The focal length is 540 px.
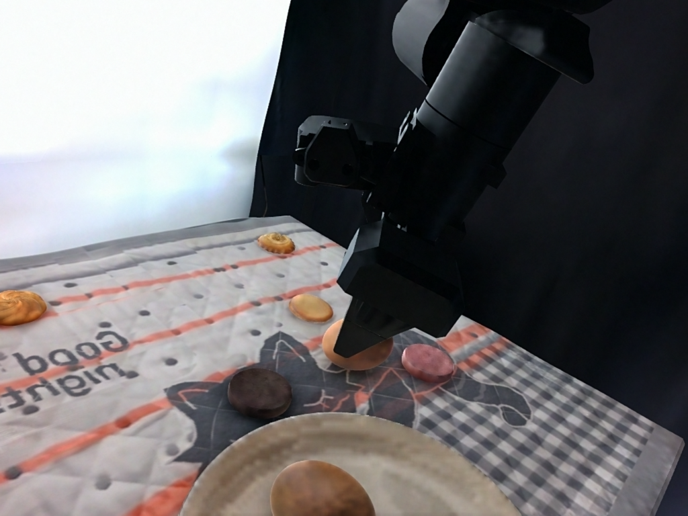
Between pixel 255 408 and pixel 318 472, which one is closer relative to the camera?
pixel 318 472

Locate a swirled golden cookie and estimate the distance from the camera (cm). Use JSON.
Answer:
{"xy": [23, 307], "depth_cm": 40.0}

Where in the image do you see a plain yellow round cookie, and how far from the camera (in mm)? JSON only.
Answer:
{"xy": [308, 306], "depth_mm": 496}

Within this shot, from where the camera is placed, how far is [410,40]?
33.9 centimetres

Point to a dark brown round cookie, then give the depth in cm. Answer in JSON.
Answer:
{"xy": [250, 398], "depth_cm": 36.9}

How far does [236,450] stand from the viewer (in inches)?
12.17

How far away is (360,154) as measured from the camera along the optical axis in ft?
0.95

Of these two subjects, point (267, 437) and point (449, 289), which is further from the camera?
point (267, 437)

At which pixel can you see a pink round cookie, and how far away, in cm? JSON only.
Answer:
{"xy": [430, 357], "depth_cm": 46.8}

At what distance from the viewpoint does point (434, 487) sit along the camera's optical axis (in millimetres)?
337

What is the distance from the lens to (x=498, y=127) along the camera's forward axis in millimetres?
280

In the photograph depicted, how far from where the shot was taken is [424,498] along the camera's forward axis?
1.087ft

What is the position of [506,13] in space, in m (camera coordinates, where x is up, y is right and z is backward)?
(0.124, 0.083, -0.273)

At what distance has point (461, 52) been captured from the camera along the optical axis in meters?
0.28

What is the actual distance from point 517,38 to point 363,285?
14.0cm

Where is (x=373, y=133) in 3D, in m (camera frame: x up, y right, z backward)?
(0.073, 0.017, -0.313)

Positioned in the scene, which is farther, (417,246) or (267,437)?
(267,437)

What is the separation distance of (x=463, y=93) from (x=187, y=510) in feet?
0.83

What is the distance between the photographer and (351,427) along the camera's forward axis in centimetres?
35.2

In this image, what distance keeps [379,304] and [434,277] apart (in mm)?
29

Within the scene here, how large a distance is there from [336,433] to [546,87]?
0.791 ft
